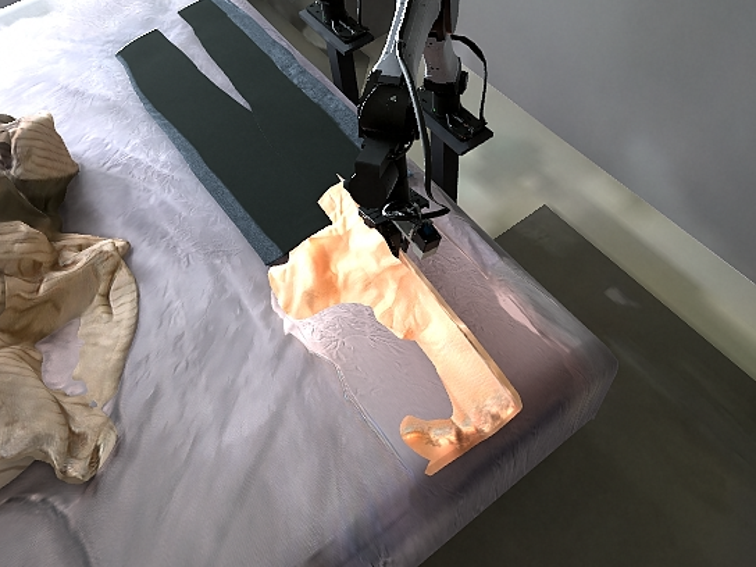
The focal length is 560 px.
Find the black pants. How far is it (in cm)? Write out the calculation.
Location: (277, 154)
Endpoints: (189, 165), (308, 72)
Size in pixels = sqrt((308 - 189)^2 + (165 - 72)^2) = 151 px
Actual size ≈ 37.2 cm
Depth = focal length * actual size / size in pixels = 560 * 37.2 / 151 = 138.0 cm
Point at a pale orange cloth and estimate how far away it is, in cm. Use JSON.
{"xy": [388, 289], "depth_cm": 106.0}
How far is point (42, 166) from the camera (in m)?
1.17
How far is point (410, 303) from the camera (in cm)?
103.2
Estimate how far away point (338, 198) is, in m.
1.16
